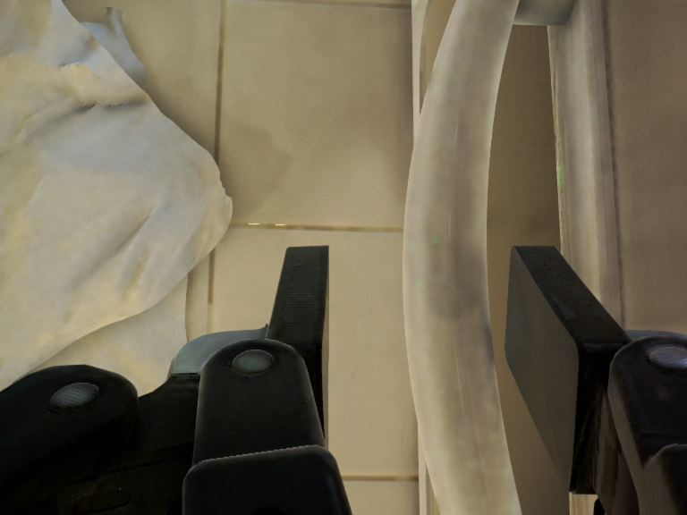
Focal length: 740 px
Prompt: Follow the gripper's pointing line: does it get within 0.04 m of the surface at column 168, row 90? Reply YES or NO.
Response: NO

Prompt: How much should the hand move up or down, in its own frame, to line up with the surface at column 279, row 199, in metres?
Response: Down by 0.048 m

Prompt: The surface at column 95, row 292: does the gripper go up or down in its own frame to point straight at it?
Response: Down

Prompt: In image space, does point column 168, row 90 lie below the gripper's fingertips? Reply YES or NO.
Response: NO

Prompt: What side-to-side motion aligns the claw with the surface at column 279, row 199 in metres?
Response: Left by 0.043 m

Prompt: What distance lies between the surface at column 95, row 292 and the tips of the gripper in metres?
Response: Roughly 0.203 m

